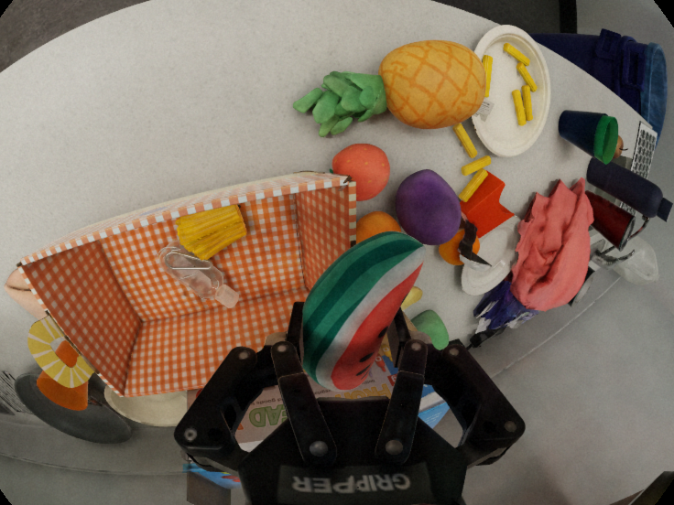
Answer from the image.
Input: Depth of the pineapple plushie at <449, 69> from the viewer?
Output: The camera sees the pineapple plushie at <449, 69> at a depth of 6.8 inches.
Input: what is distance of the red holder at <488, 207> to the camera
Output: The estimated depth of the red holder at <488, 207> from the camera is 13.0 inches.
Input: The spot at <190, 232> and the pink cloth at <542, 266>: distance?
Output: The pink cloth at <542, 266> lies at a distance from the spot at <190, 232> of about 21.2 inches.
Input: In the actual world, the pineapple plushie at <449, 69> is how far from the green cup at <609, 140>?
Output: distance from the pineapple plushie at <449, 69> to the green cup at <609, 140> is roughly 15.4 inches
